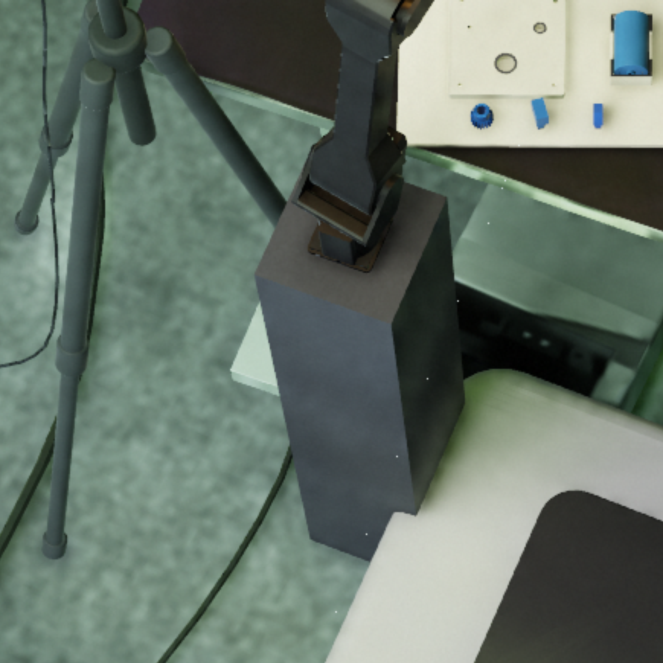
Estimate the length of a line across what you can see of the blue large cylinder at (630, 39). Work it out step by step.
Actual span ≈ 6.2 cm
Edge pixels: (630, 11), (630, 74)
Apparent span = 74 - 11 = 63 px
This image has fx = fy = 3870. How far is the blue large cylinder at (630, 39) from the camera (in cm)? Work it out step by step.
Depth = focal length · actual span / apparent span = 3870 · 6.2 / 63 = 380.9 cm
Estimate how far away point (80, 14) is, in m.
4.621
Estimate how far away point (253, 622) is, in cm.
433.0
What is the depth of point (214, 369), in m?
4.445
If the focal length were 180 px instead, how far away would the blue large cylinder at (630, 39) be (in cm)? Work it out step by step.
Depth = focal length · actual span / apparent span = 180 · 6.2 / 63 = 17.7 cm
